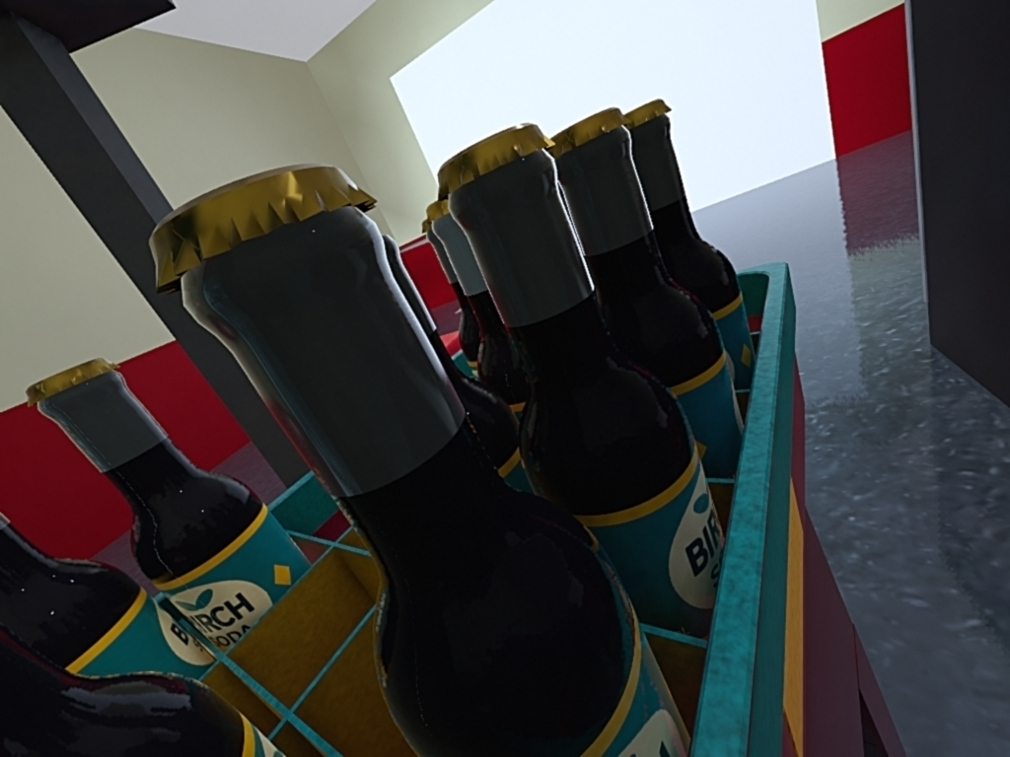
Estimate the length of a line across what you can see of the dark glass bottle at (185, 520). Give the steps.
True size ≈ 13.1 cm
Opposite edges: (44, 379), (271, 606)
Size in pixels = sqrt((271 - 44)^2 + (606 - 379)^2) = 321 px
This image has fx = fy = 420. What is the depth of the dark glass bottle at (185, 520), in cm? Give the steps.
Depth = focal length * true size / size in pixels = 420 * 13.1 / 321 = 17.1 cm
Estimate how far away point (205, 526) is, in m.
0.184
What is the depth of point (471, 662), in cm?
6.4
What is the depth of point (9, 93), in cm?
29.0
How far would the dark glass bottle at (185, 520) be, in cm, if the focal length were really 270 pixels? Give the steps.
Depth = focal length * true size / size in pixels = 270 * 13.1 / 321 = 11.0 cm
